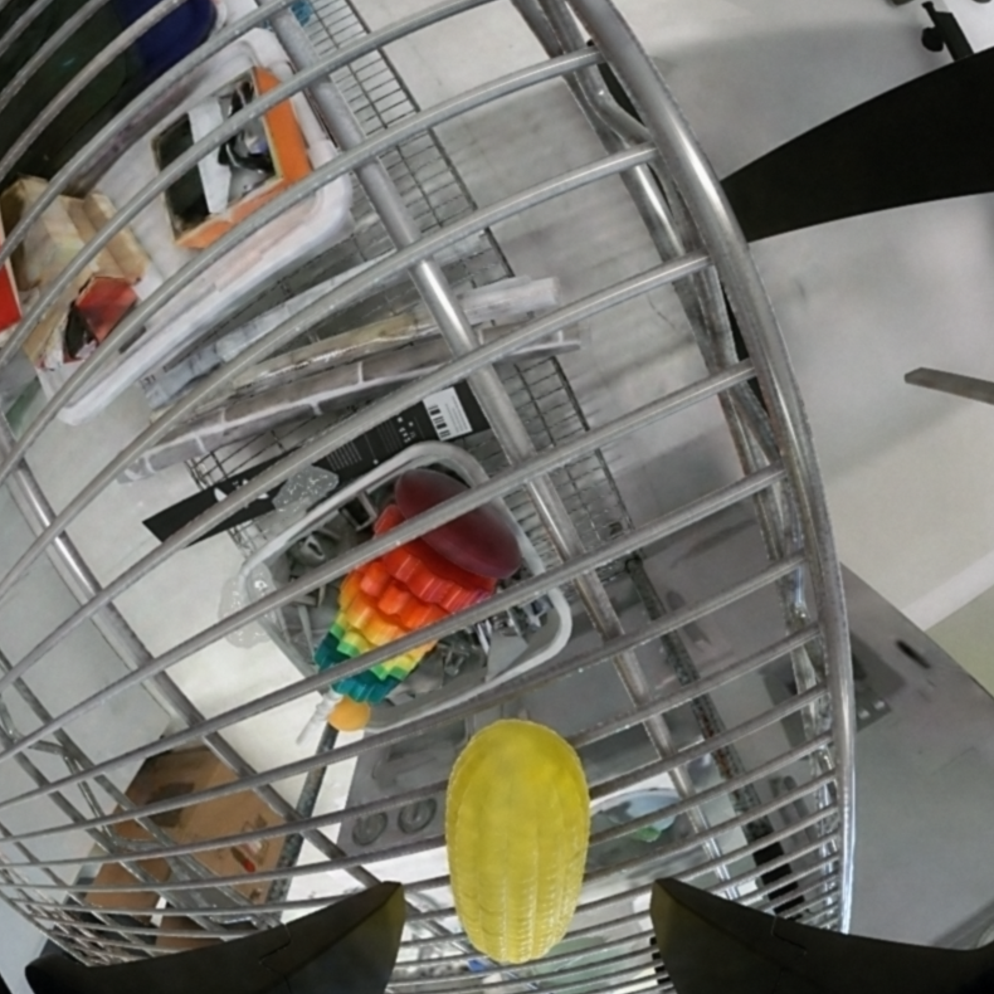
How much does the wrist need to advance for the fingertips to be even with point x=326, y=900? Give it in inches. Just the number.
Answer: 1.7
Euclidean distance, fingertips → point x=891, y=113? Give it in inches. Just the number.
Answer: 17.5
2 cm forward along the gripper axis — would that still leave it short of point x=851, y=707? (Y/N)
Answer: N
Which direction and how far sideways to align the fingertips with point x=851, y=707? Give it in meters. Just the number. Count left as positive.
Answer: -0.079
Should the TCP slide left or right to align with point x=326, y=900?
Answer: left
